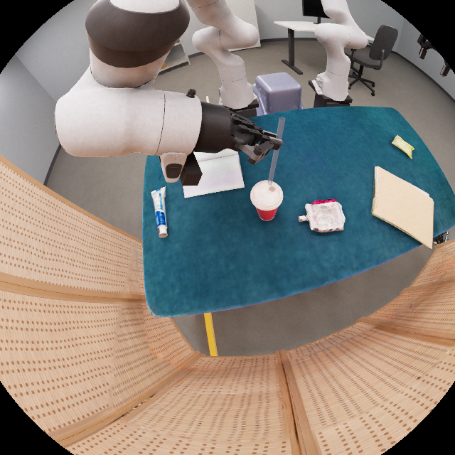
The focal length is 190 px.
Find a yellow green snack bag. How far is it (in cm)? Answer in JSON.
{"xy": [397, 141], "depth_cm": 52.9}
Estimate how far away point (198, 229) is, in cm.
58.5
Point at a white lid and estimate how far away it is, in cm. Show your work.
Location: (264, 193)
Edges: (250, 195), (282, 195)
Span in the image = 282 − 250 = 32 px
True span ≈ 7.9 cm
Distance from the camera = focal length × true span ÷ span in the image = 190 × 7.9 ÷ 32 = 46.9 cm
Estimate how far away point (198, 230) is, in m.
0.58
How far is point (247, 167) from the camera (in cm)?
63.0
